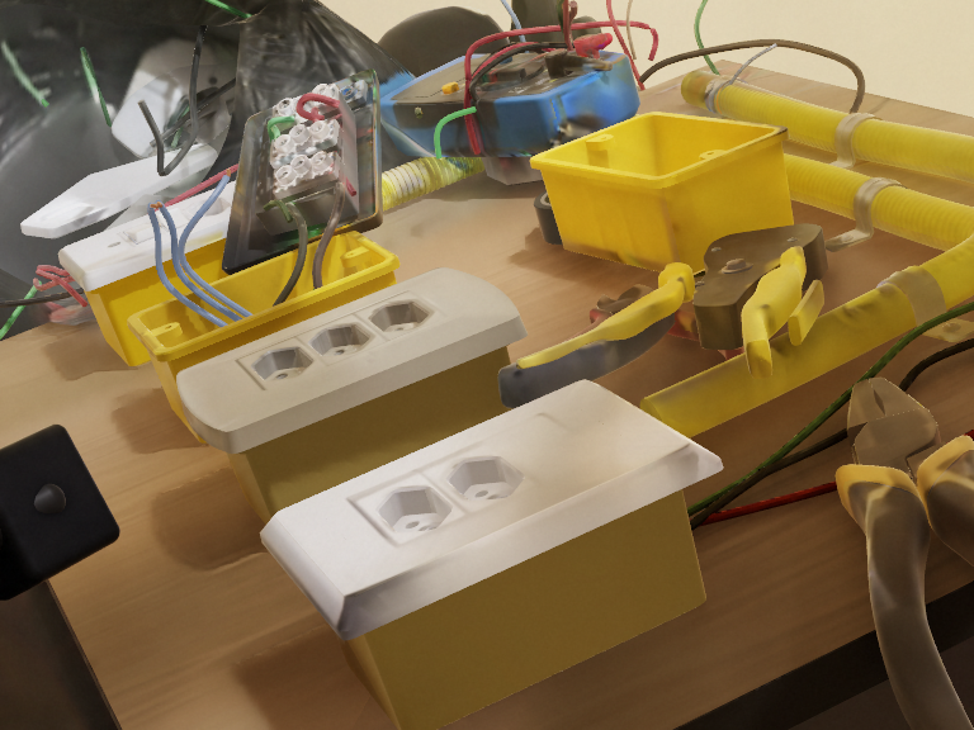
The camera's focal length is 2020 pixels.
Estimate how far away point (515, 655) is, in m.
0.57
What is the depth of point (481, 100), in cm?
100.6
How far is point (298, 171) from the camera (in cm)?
88.8
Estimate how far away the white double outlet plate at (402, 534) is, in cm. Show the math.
Physical size ≈ 11.4 cm
Edges: (296, 584), (657, 419)
Size in the image = √((657 − 296)² + (584 − 419)²) = 397 px
Distance = focal length × physical size / size in the image = 2020 × 11.4 / 397 = 58.0 cm
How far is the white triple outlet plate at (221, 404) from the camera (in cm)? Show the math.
Physical size ≈ 12.1 cm
Edges: (187, 420), (504, 293)
Size in the image = √((504 − 187)² + (420 − 293)²) = 341 px
Distance = focal length × physical size / size in the image = 2020 × 12.1 / 341 = 71.7 cm
